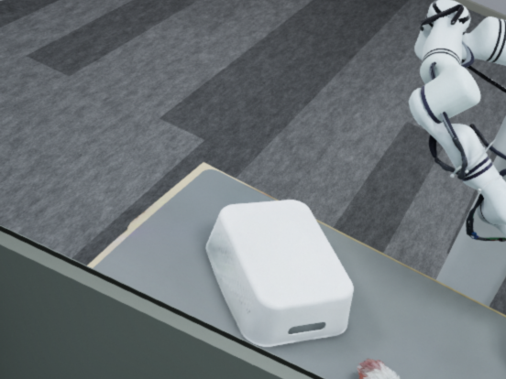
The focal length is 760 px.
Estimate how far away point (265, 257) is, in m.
1.33
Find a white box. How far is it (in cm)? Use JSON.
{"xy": [265, 274], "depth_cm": 130.0}
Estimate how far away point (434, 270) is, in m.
2.80
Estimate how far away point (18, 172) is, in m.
2.60
